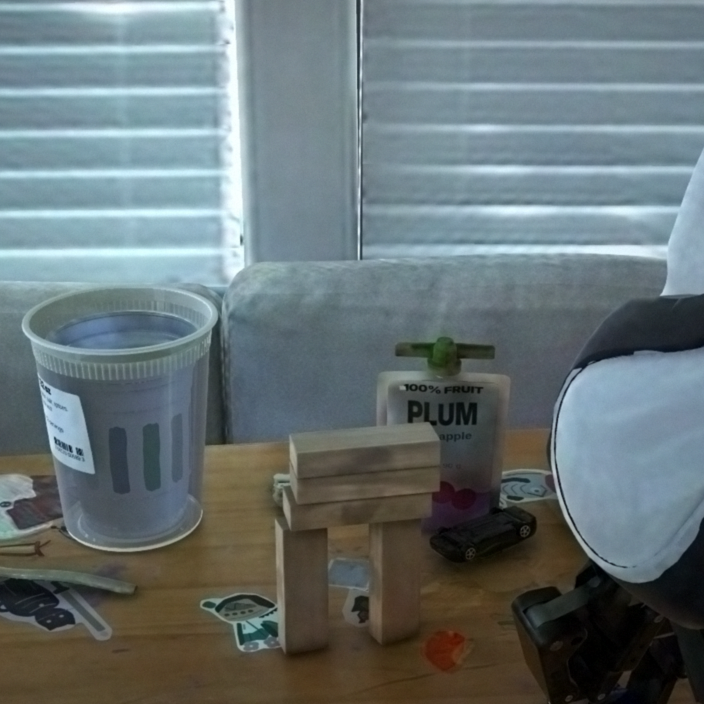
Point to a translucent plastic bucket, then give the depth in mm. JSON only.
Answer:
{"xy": [154, 437], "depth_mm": 851}

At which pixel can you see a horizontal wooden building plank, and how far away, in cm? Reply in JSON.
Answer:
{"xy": [413, 505], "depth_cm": 75.9}

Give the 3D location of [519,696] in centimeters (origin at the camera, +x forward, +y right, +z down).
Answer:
(74.4, 8.6, 17.7)

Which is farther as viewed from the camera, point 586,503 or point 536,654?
point 536,654

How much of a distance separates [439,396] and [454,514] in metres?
0.08

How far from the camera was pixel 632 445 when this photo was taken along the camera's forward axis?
40.9 centimetres

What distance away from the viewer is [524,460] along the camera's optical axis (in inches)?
39.47

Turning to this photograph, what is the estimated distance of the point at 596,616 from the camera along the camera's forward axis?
0.63 metres

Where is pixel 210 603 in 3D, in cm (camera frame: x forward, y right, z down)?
(82.9, -8.1, 14.4)

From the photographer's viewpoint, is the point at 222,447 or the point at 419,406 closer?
the point at 419,406

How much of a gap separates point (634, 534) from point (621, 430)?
0.03 metres

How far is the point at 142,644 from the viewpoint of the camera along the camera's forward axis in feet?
2.59

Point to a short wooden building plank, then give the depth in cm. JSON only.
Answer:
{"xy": [316, 492], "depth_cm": 74.5}

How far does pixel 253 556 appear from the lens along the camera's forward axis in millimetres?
880

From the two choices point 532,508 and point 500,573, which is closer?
point 500,573

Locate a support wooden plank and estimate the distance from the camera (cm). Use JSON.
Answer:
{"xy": [304, 613], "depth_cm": 77.3}

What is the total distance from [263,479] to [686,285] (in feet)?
1.65

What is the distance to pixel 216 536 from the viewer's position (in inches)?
35.55

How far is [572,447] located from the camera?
17.11 inches

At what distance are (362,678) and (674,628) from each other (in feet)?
0.85

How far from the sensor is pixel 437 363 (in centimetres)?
86.1
